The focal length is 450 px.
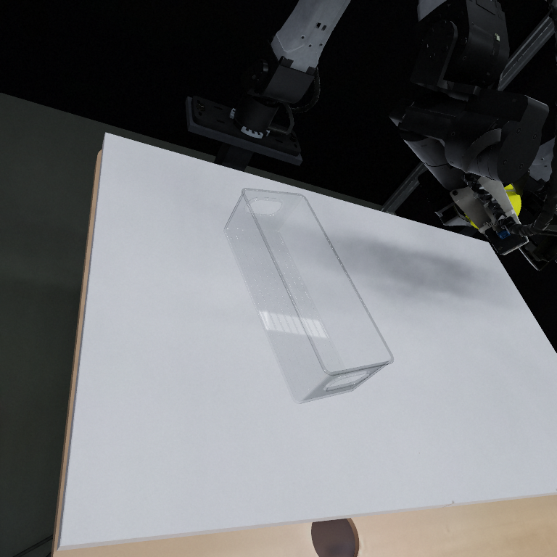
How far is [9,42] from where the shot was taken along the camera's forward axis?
56.25 inches

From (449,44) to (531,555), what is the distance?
1.886 feet

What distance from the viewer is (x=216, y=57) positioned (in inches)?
62.01

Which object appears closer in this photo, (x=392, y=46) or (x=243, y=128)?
(x=243, y=128)

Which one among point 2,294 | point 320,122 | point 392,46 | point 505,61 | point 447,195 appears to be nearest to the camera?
point 505,61

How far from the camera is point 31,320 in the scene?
1104mm

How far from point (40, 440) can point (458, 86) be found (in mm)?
1013

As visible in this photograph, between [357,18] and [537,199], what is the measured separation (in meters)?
1.208

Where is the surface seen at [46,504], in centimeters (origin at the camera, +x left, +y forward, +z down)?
(46.4, 89.1, 45.2)

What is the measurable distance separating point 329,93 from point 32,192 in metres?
1.135

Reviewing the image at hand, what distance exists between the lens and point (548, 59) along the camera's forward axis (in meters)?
1.705

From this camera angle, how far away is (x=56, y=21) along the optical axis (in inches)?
54.73

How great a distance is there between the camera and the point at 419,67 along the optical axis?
0.429 m

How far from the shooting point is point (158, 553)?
14.09 inches

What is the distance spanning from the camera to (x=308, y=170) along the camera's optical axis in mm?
2055

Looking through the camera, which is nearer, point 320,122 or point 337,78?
point 337,78

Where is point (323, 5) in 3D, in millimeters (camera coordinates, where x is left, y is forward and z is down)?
(-59, 587, -360)
